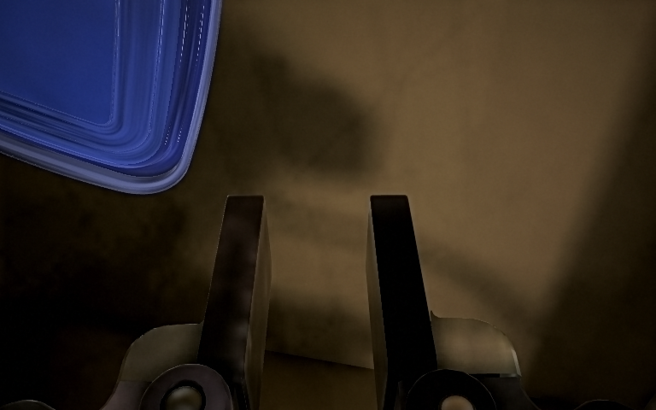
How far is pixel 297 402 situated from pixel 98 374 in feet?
0.35

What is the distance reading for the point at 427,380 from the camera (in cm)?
7.8

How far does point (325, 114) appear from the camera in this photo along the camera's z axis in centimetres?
20.8

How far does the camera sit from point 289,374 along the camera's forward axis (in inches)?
12.18

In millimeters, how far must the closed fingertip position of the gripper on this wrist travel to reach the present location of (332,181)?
113

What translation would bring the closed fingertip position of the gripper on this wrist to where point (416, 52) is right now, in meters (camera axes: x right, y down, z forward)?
(0.029, -0.054, 0.068)

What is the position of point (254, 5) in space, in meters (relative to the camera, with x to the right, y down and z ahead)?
(-0.023, -0.063, 0.185)

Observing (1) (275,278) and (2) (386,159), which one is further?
(1) (275,278)

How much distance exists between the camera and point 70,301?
328 mm

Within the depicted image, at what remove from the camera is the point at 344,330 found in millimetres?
293

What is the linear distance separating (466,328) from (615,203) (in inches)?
5.71

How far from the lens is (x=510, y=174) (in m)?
0.21

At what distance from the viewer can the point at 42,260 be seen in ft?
1.00

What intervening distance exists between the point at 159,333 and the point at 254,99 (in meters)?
0.13

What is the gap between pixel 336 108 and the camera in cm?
20.5

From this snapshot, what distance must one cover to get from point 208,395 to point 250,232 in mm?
32

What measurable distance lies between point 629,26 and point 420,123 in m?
0.07

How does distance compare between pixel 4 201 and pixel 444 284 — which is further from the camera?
pixel 4 201

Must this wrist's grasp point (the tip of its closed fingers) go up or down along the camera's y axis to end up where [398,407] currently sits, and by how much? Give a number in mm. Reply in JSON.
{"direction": "down", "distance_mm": 23}

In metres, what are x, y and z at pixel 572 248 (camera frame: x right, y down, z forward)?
(0.095, 0.017, 0.226)

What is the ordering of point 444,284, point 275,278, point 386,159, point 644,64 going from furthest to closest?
point 275,278 → point 444,284 → point 386,159 → point 644,64

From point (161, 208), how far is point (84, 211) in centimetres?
4.1

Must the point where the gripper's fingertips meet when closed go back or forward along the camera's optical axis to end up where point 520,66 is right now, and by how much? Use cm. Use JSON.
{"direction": "forward", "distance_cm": 6.4}

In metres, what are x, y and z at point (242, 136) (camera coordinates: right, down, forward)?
(-0.033, -0.026, 0.222)

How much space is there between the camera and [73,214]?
275mm

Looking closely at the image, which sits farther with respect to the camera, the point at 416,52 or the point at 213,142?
the point at 213,142

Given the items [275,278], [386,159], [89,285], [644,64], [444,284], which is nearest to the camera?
[644,64]
